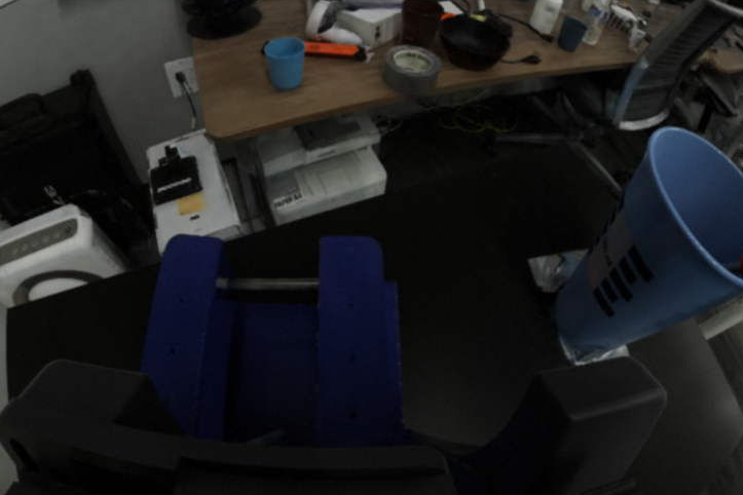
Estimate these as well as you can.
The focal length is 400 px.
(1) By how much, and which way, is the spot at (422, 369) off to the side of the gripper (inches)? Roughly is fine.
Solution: right by 2 inches
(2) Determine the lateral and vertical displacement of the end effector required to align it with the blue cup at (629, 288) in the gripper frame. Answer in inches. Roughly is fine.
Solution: right by 5 inches, up by 2 inches
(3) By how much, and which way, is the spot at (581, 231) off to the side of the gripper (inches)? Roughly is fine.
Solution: right by 7 inches
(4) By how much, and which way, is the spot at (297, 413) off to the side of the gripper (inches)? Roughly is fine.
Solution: left by 1 inch
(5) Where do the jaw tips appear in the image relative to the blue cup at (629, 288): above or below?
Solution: below
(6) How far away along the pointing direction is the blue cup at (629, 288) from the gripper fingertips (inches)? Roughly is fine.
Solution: 1 inch
